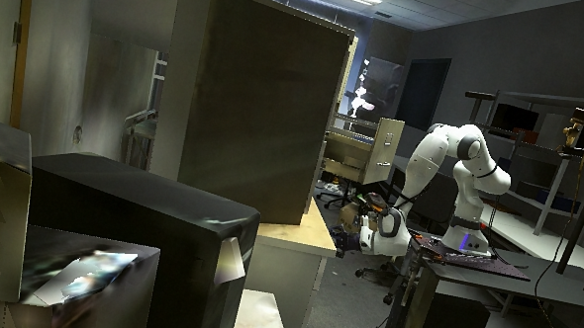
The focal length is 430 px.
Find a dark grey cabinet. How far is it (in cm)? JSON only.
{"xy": [226, 36], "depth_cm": 119.3}
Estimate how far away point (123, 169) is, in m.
0.967
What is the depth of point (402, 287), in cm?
228.6
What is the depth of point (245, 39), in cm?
122.2
